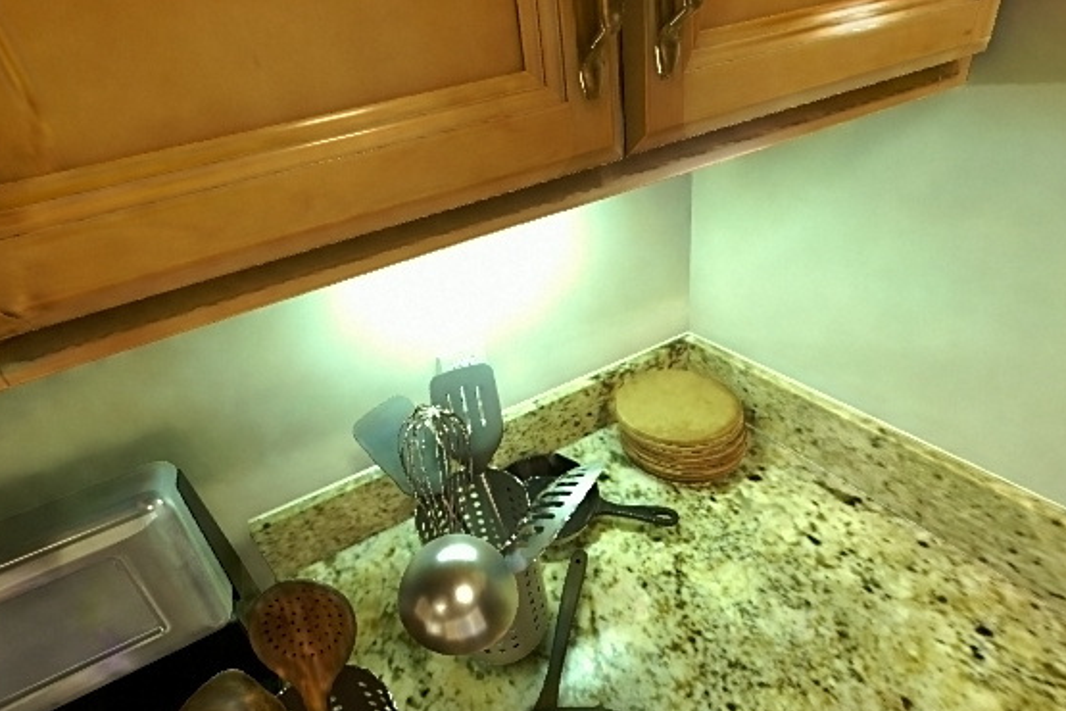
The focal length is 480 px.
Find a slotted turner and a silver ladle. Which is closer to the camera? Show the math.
Slotted turner: pixel (486, 381), depth ≈ 51.7 cm
Silver ladle: pixel (442, 617), depth ≈ 33.1 cm
Depths: 33.1 < 51.7
Answer: silver ladle
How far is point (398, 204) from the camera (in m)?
0.239
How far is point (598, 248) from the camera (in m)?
0.706
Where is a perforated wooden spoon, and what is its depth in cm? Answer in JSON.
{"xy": [300, 617], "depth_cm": 36.9}
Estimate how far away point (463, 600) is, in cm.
33.3
